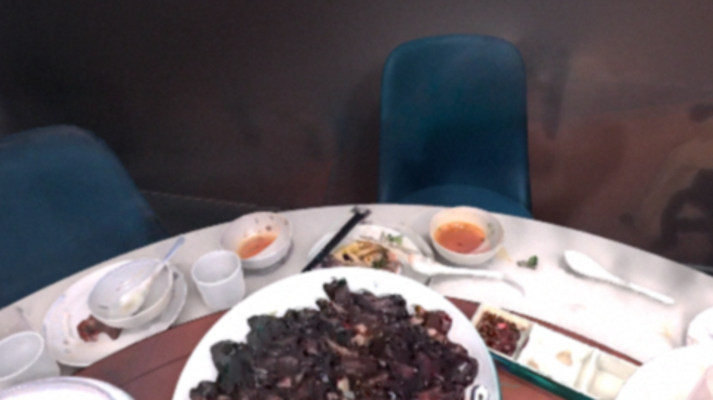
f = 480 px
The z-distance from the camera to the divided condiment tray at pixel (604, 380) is 555 millimetres.
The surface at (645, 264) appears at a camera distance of 765 millimetres.
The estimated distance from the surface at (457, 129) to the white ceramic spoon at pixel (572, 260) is 795 millimetres.
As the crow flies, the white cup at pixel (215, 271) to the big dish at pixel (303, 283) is 188 millimetres.
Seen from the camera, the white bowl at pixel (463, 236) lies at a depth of 817 millimetres.
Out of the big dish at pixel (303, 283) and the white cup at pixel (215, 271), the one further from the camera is the white cup.
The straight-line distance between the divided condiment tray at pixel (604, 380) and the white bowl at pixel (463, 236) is 318 millimetres.
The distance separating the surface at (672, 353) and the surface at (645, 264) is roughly 344 millimetres.
